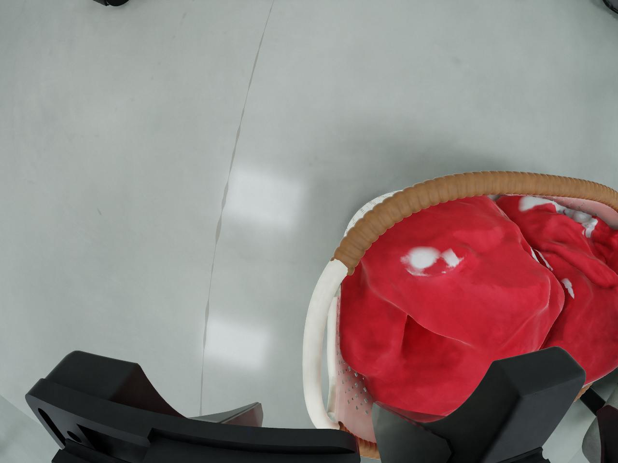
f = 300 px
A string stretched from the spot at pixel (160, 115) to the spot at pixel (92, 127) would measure 9.6 cm.
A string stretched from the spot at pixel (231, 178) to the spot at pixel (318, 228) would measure 10.1 cm.
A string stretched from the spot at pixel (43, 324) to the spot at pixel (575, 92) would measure 85.6 cm.
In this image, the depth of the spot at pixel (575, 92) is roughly 26.3 cm.
